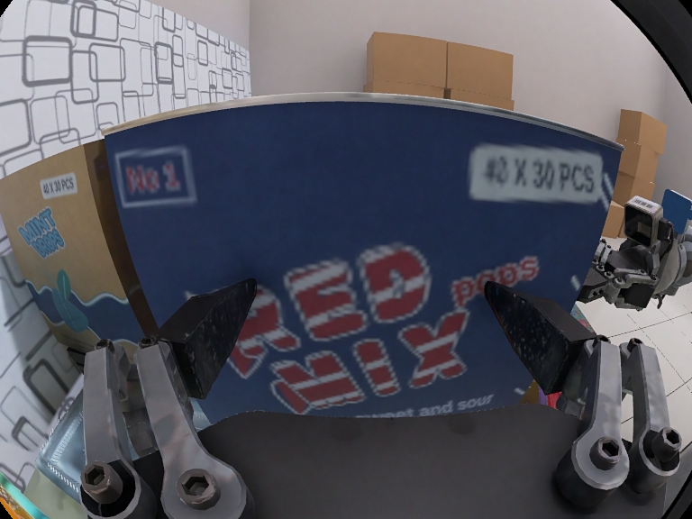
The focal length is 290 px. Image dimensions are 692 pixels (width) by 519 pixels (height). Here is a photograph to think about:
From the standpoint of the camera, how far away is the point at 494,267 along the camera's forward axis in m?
0.118

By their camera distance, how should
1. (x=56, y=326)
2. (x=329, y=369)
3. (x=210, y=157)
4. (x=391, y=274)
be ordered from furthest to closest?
(x=56, y=326), (x=329, y=369), (x=391, y=274), (x=210, y=157)

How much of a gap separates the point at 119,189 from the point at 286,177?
82mm

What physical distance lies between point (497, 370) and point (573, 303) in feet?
0.202

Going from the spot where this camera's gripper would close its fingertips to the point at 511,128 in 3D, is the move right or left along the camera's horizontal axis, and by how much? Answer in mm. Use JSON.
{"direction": "right", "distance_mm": 50}

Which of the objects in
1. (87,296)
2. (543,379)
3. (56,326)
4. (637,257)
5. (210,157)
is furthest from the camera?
(56,326)

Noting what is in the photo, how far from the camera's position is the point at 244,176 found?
0.331 ft

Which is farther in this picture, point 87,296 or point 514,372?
point 87,296

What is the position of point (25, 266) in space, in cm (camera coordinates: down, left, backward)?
(0.9, 43.8, -22.3)

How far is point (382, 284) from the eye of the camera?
0.123m

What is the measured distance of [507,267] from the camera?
118mm

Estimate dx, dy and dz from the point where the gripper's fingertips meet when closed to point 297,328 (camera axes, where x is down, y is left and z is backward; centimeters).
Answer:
(2.5, 3.5, -0.3)

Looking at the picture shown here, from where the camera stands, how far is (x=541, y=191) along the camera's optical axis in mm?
101

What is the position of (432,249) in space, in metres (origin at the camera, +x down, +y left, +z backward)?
(-0.004, -0.035, -0.114)

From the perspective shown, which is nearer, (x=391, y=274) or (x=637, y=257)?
(x=391, y=274)

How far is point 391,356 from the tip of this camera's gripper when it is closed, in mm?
46

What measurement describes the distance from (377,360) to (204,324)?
9.8 centimetres

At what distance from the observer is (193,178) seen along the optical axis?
101 millimetres

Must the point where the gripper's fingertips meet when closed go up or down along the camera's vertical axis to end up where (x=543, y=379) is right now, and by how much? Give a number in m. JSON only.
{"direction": "down", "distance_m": 0.030}

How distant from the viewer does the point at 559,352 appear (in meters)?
0.065

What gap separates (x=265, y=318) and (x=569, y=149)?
157 millimetres

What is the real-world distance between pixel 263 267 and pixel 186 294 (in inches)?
1.84

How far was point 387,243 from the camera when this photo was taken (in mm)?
114

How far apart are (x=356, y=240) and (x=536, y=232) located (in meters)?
0.081

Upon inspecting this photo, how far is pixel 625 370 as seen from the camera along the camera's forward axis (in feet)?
0.147

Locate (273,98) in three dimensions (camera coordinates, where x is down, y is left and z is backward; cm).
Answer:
(-5.4, 2.5, -8.6)
